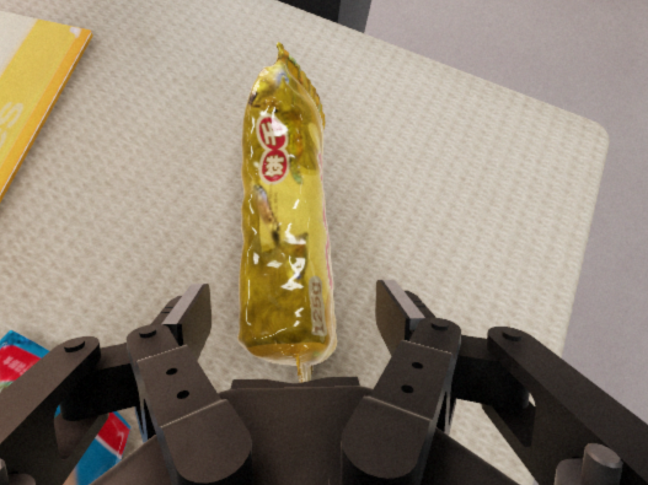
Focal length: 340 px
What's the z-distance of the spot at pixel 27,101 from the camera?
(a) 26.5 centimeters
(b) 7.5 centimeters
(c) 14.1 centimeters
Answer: a
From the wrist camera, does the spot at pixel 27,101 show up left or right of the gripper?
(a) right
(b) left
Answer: b
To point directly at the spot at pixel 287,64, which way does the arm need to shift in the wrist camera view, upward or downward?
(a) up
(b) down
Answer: a
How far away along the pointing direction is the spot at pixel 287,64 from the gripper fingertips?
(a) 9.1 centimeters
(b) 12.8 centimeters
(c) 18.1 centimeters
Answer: a
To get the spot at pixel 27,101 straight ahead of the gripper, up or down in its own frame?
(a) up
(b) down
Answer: a
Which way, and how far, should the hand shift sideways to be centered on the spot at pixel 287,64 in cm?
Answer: 0.3 centimeters to the left.
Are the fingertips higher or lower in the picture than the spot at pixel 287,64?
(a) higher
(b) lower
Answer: b
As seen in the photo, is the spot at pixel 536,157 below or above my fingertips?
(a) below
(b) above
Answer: b
